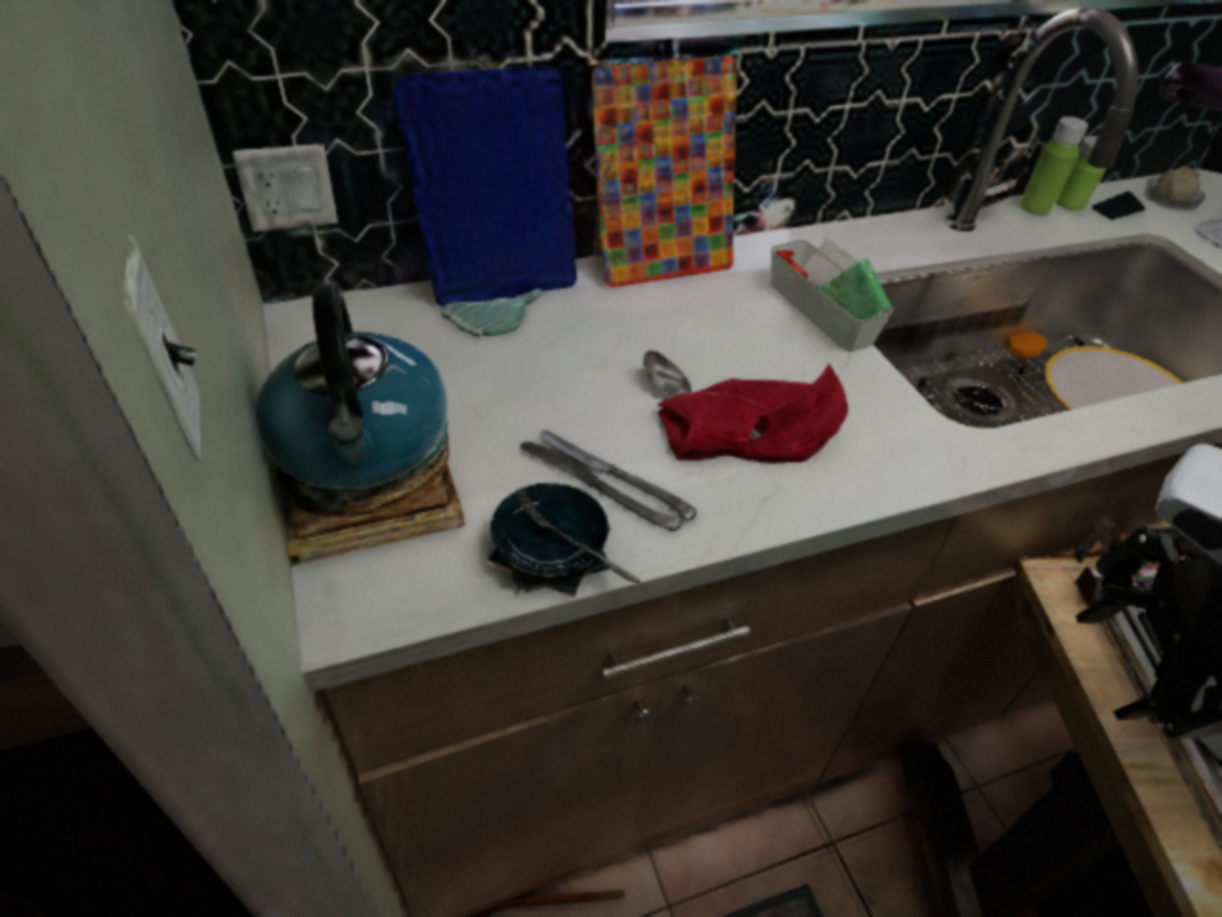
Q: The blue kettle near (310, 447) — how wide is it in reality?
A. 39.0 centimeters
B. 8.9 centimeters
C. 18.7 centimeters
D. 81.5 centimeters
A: C.
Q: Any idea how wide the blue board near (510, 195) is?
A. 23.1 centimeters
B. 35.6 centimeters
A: A.
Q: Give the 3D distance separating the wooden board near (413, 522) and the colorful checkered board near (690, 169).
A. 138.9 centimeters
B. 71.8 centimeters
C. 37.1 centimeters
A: B.
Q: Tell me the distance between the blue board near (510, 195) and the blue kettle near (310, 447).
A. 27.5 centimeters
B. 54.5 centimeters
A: B.
